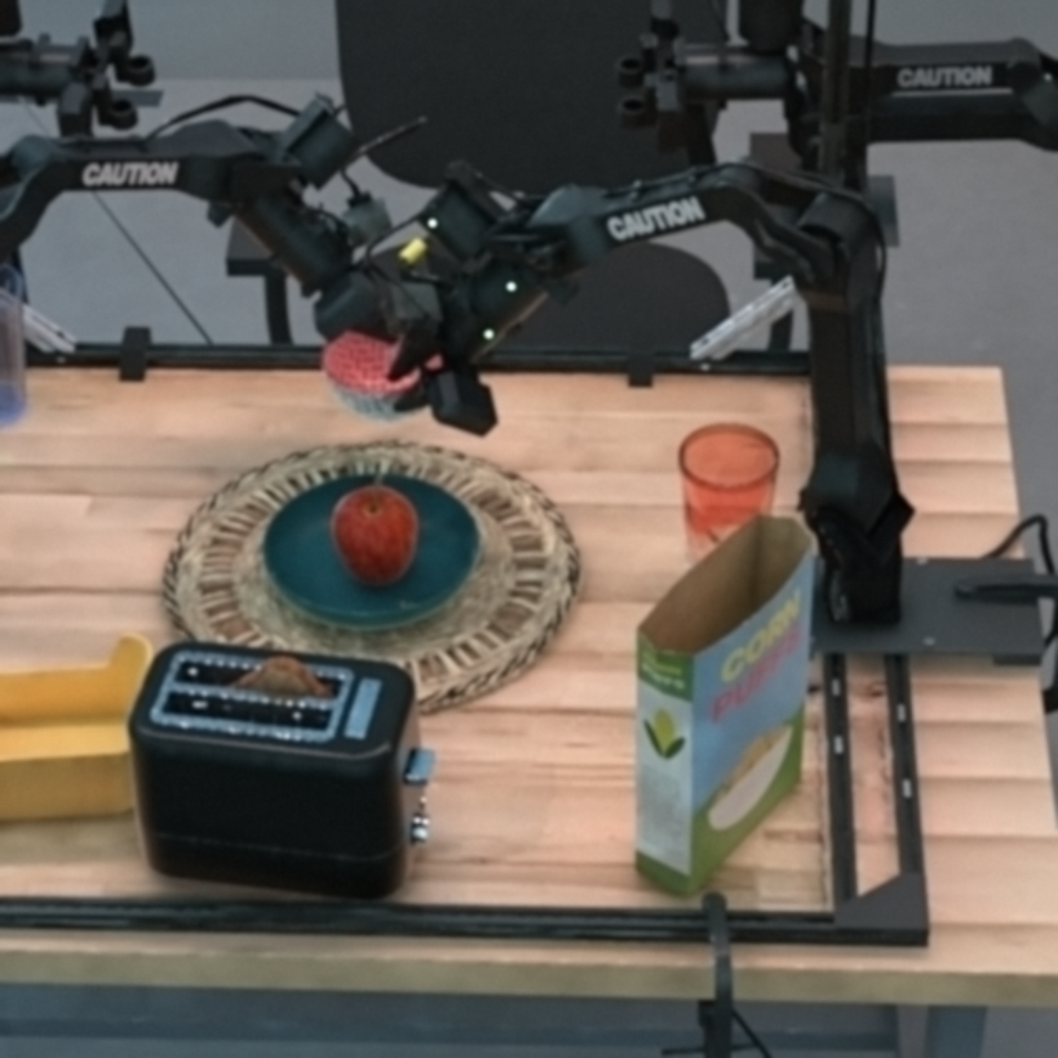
| range to the round woven placemat near (484, 580) | 2.68 m |
| the red apple near (357, 520) real width | 0.08 m |
| camera depth of the cereal box near (710, 733) | 2.29 m |
| the red apple near (357, 520) distance to camera | 2.61 m |
| the black toaster near (336, 761) distance from lens | 2.29 m |
| true distance the cereal box near (710, 733) to the black toaster near (336, 761) | 0.29 m |
